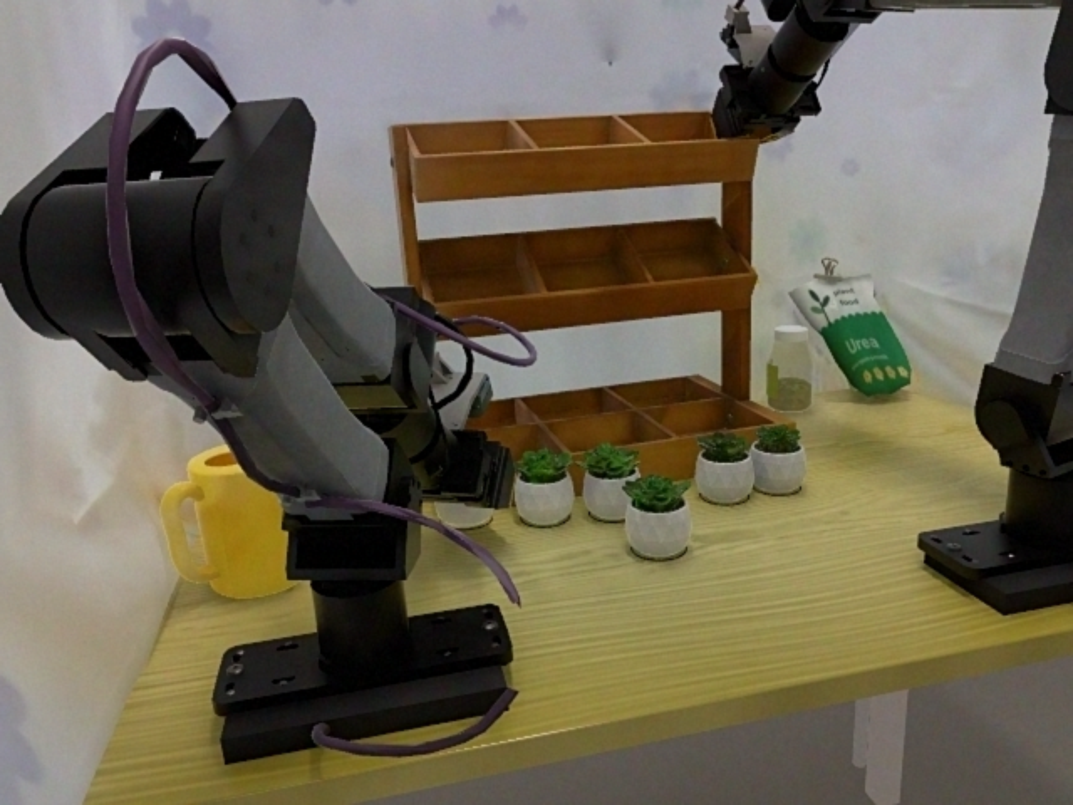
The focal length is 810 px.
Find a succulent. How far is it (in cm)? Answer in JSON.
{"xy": [718, 458], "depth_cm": 83.1}
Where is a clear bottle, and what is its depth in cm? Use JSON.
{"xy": [792, 389], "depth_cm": 110.9}
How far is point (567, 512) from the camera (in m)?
0.812
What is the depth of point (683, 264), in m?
1.014
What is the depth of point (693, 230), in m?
1.019
